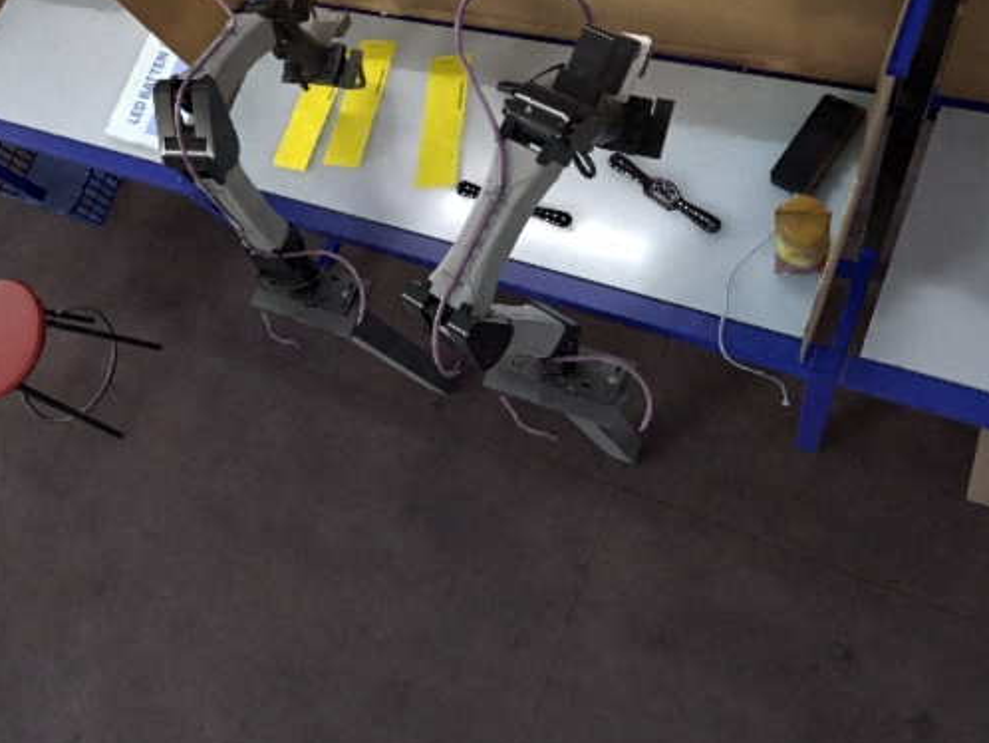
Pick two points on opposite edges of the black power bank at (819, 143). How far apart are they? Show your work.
Real size ≈ 15.3 cm
Opposite edges: (786, 191), (849, 101)
Apparent size = √((849 − 786)² + (191 − 101)²) = 110 px
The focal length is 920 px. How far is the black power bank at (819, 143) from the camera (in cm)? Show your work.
Distance = focal length × real size / apparent size = 920 × 15.3 / 110 = 128.0 cm
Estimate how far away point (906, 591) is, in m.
1.784
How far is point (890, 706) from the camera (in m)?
1.743
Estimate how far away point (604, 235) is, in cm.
144.3
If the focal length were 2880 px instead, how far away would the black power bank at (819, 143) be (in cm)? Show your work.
Distance = focal length × real size / apparent size = 2880 × 15.3 / 110 = 400.6 cm
